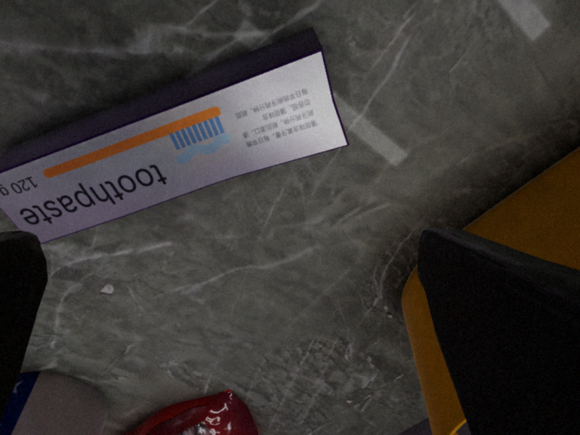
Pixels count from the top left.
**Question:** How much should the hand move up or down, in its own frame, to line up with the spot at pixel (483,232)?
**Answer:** Move 2.8 centimetres down.

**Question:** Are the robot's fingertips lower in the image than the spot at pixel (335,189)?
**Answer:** Yes.

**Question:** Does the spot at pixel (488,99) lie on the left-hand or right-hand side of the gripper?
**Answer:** From what I can see, right.

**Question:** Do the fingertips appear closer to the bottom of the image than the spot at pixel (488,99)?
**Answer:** Yes.

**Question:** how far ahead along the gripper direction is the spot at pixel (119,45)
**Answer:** Roughly 14.2 centimetres ahead of the tips.

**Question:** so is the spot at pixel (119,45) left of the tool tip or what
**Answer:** Yes.

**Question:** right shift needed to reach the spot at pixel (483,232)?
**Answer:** Yes.

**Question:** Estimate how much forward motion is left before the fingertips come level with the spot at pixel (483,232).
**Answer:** Close to 16.5 centimetres.

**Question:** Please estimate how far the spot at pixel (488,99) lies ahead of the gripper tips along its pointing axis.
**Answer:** The spot at pixel (488,99): 15.5 centimetres.

